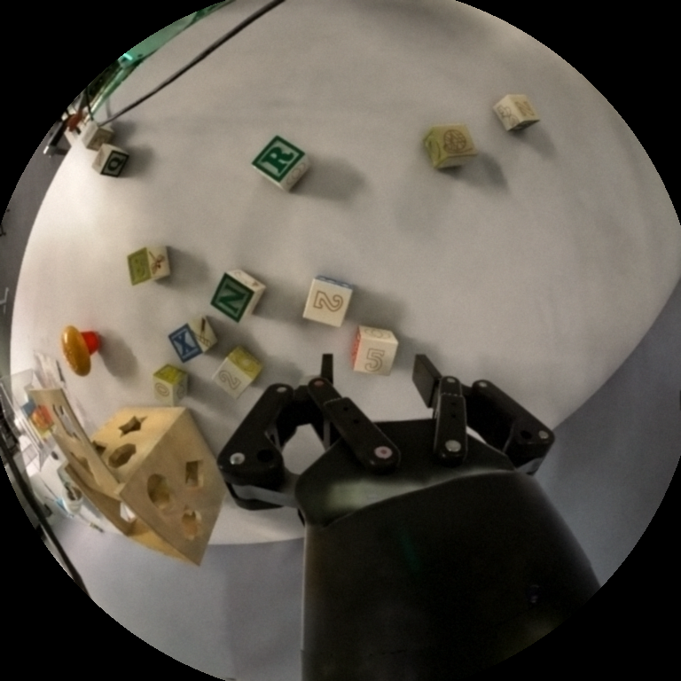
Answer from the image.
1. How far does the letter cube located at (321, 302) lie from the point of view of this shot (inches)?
About 7.0 in
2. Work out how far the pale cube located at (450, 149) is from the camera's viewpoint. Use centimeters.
About 13.4 cm
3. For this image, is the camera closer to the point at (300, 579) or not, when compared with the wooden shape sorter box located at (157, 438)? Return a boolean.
False
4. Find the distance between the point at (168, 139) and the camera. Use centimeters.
About 14.7 cm
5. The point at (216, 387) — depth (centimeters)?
About 23.8 cm
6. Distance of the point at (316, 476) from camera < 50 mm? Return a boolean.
False
